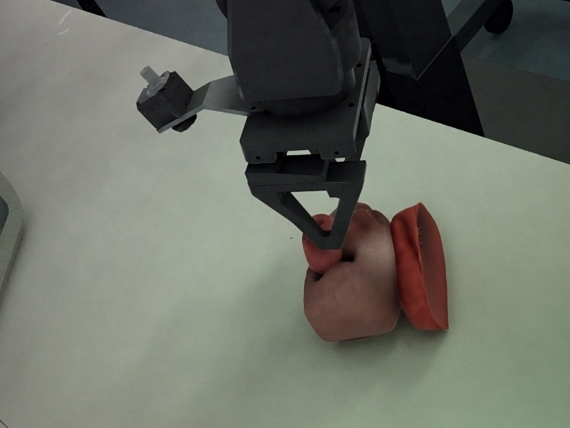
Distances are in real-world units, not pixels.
**Question:** Please give distance of the point at [344, 72] from the point at [89, 139]. Tell me briefly.
**Answer:** Best guess: 47.0 centimeters.

**Question:** Tell me if the point at [134, 322] is farther away than the point at [78, 23]. Yes or no?
**Answer:** No.

**Question:** I want to know how far the point at [344, 72] is from the camera. Tell me briefly.
**Answer:** 47.4 centimeters, roughly.

**Question:** Measure the straight-line distance from the point at [228, 191] to the point at [78, 23]. Tell me briefly.
**Answer:** They're about 39.4 centimeters apart.

